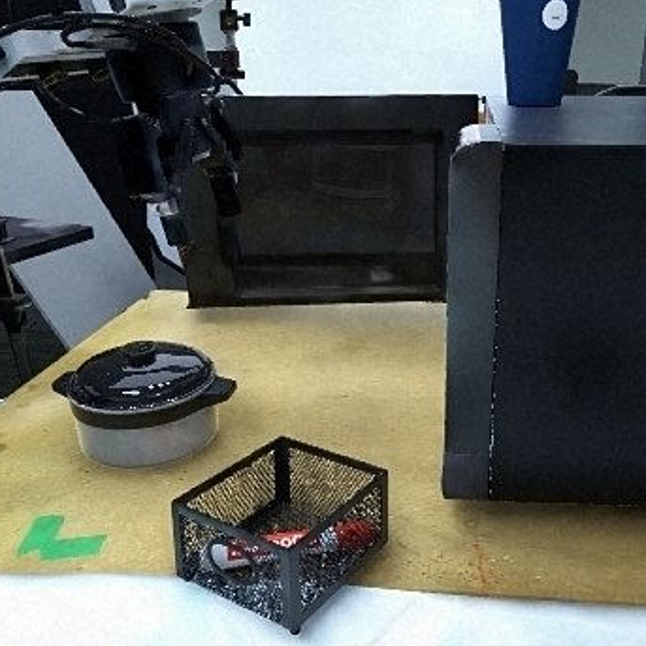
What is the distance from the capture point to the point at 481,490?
1.710ft

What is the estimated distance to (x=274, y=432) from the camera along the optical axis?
68.8 cm

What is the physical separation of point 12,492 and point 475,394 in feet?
1.273

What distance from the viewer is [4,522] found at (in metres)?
0.584

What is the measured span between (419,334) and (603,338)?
44.2 cm

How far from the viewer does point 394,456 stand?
0.635 metres

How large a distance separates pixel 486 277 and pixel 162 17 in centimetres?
32.0

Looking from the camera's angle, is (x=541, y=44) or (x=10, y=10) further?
(x=10, y=10)

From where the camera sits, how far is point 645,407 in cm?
47.0

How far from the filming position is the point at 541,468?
50.3cm

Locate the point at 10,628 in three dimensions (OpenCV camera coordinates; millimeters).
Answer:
(-190, 190, 477)

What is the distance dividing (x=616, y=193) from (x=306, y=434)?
374mm

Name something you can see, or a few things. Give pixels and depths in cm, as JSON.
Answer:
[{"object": "black mesh basket", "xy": [283, 479], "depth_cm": 57.3}, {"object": "pot lid", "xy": [115, 385], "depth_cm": 62.7}]

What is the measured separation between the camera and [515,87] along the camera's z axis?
68.4 cm

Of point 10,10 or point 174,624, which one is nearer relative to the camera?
point 174,624

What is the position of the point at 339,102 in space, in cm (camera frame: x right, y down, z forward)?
(2.5, -26.4, 86.1)

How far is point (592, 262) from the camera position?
1.450 feet
